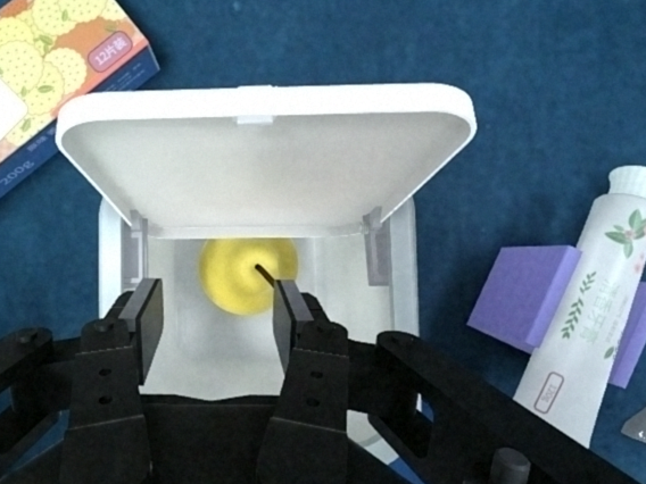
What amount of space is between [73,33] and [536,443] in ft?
1.17

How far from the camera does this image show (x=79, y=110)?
93 millimetres

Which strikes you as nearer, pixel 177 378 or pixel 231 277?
pixel 231 277

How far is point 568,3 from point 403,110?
15.40 inches

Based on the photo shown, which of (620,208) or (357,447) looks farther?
(620,208)

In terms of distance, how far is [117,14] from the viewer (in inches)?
11.25

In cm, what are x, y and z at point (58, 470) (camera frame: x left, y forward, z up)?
(4.2, 5.8, -3.6)

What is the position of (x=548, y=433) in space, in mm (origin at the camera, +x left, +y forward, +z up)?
(-38, 86, -34)

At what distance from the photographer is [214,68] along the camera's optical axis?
0.35 meters

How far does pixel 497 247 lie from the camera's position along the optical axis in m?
0.39

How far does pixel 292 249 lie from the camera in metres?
0.29

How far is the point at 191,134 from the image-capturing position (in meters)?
0.12

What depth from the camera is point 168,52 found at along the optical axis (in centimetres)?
33.8

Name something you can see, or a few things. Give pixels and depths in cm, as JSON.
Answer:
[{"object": "white tube", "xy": [602, 294], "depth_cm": 32.1}, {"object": "purple holder", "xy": [531, 272], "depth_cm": 34.4}]

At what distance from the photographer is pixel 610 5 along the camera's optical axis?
0.42 metres

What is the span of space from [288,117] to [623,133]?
39.7 cm

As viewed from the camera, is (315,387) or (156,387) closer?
(315,387)

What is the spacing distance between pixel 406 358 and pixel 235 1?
355 mm
